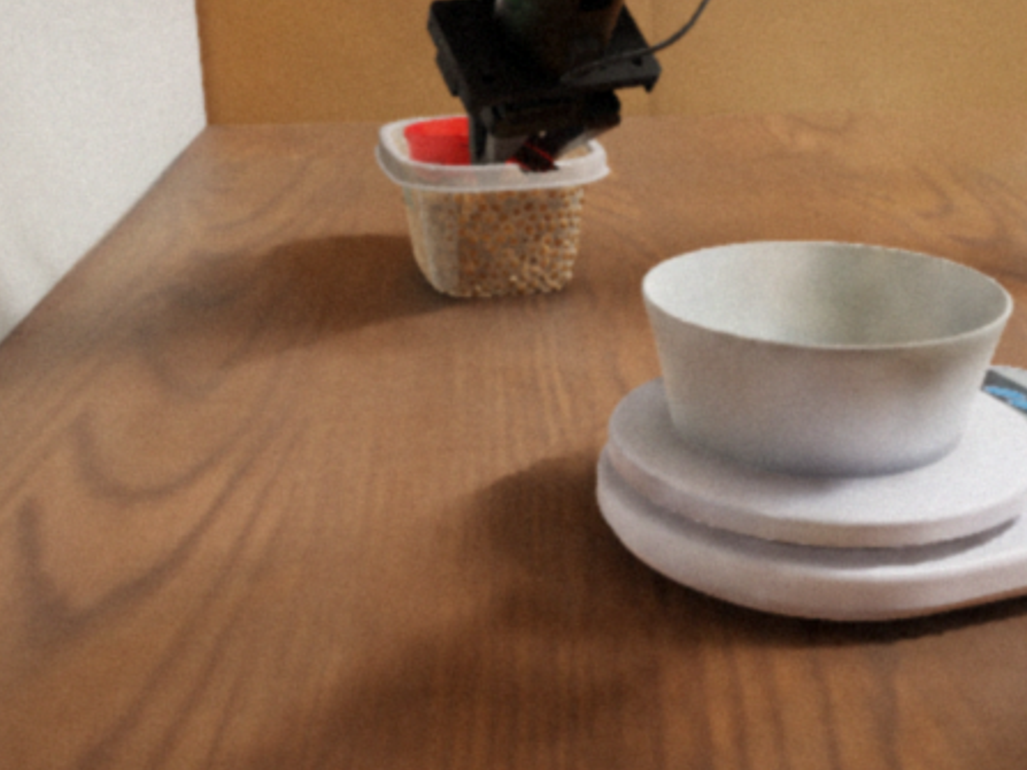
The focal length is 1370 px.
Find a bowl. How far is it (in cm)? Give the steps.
Position in the image: (881, 378)
Endpoints: (659, 360), (989, 360)
Size in pixels = 989 − 659 = 330 px
Actual size ≈ 10.2 cm
Depth = focal length × actual size ÷ size in pixels = 1370 × 10.2 ÷ 330 = 42.3 cm
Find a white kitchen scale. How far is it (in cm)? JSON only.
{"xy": [908, 555], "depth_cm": 41.0}
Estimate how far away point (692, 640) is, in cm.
41.0
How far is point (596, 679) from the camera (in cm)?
39.1
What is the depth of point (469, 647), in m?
0.407
